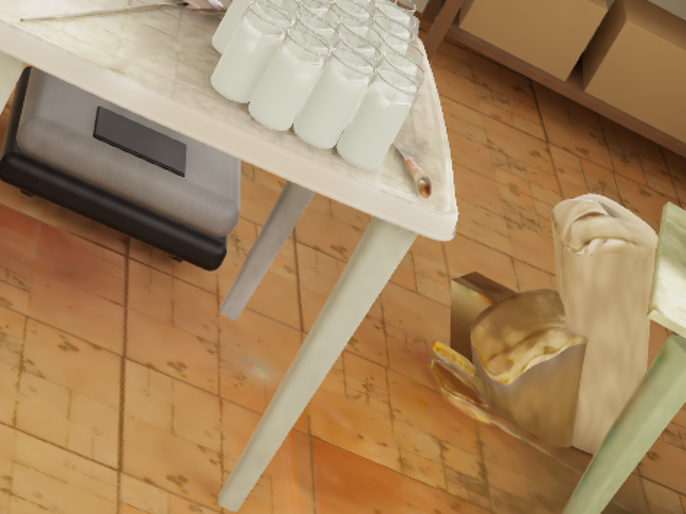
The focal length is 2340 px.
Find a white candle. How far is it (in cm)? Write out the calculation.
Pixel: (384, 98)
Endpoints: (351, 163), (403, 74)
Apparent size = sqrt((403 - 351)**2 + (163 - 74)**2) = 103 px
Real size ~ 16.8 cm
Depth = focal length * real size / apparent size = 2340 * 16.8 / 103 = 381.7 cm
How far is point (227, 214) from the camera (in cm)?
463.6
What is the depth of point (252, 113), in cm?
373.0
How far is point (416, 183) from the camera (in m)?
3.783
